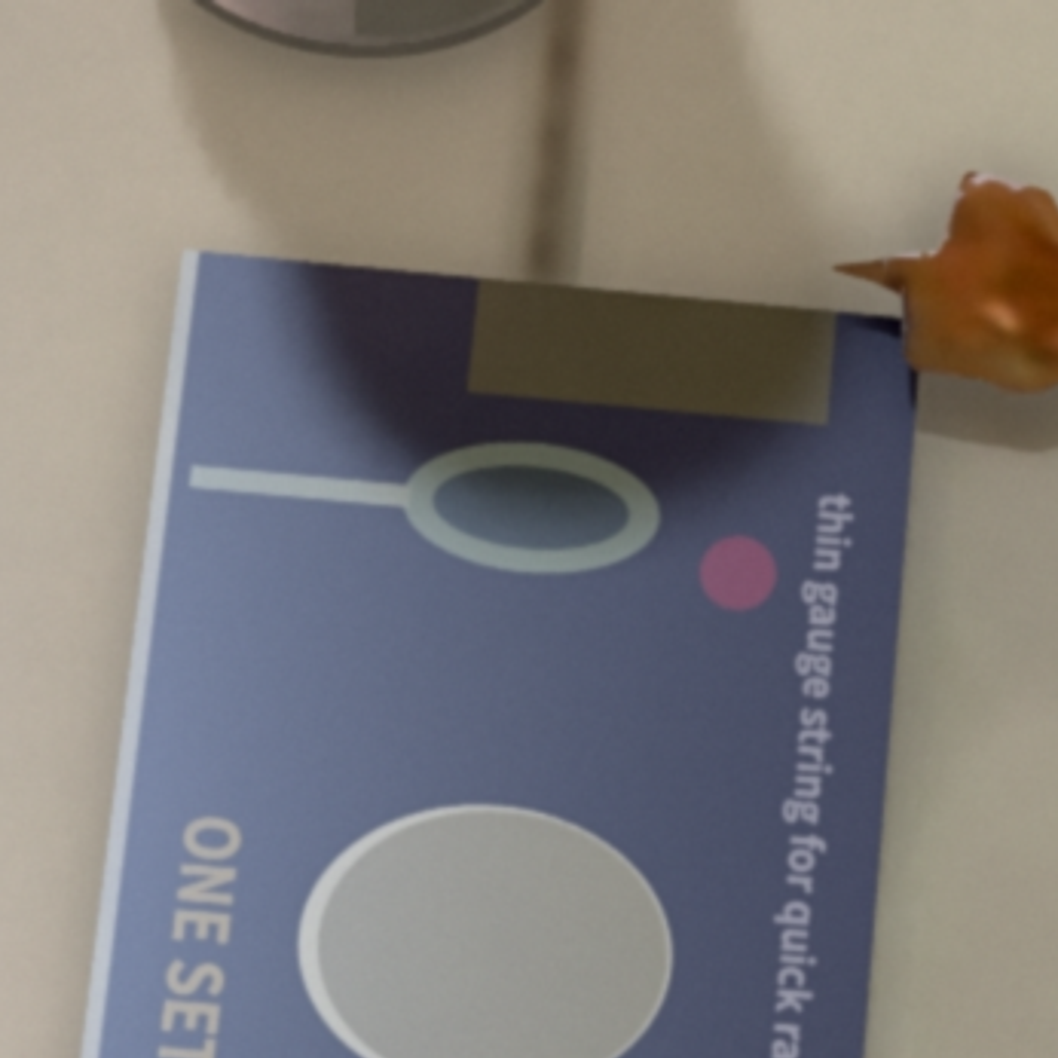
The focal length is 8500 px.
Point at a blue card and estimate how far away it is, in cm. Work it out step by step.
Position in the image: (576, 802)
Endpoints: (122, 721), (886, 791)
Size in pixels = √((886 - 122)² + (791 - 721)²) = 767 px
Real size ≈ 9.4 cm
Depth = focal length · real size / size in pixels = 8500 · 9.4 / 767 = 104.2 cm
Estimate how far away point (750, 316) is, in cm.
107.1
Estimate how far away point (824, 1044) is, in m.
1.028
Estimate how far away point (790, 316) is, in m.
1.072
